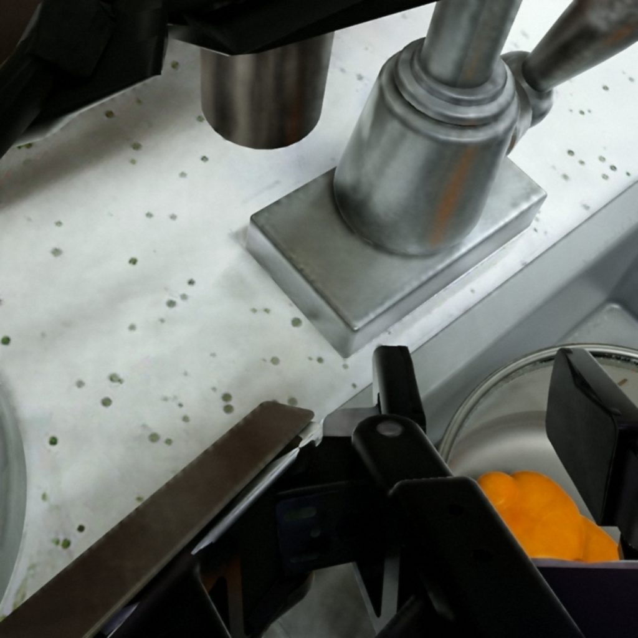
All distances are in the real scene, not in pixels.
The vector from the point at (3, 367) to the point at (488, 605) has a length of 176 millimeters.
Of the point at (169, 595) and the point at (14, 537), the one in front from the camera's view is the point at (169, 595).
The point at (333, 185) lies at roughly 244 millimeters from the camera.
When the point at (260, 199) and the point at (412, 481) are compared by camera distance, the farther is the point at (260, 199).
